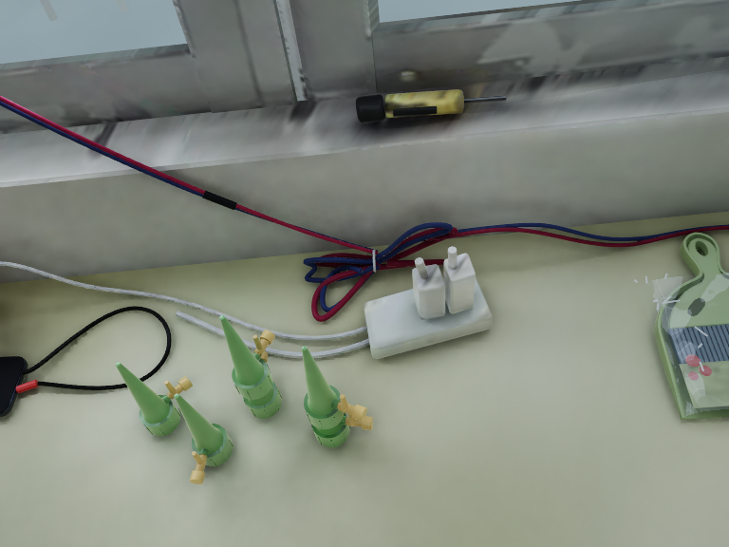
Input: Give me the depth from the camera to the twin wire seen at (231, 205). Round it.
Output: 60 centimetres.
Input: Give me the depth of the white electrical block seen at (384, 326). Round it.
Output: 60 centimetres.
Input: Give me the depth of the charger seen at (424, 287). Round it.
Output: 56 centimetres.
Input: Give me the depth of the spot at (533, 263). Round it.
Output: 65 centimetres.
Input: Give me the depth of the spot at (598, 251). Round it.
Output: 65 centimetres.
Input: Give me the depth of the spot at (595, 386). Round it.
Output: 57 centimetres.
